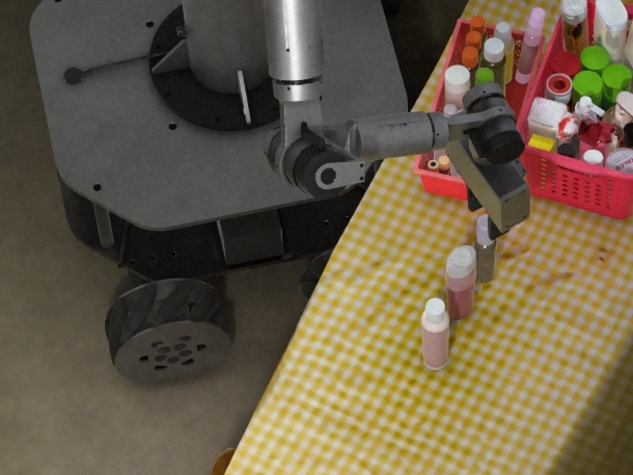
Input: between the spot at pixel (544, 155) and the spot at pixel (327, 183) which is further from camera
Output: The spot at pixel (544, 155)
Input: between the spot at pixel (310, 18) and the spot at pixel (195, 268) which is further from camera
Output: The spot at pixel (195, 268)
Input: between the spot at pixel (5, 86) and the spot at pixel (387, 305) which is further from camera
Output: The spot at pixel (5, 86)
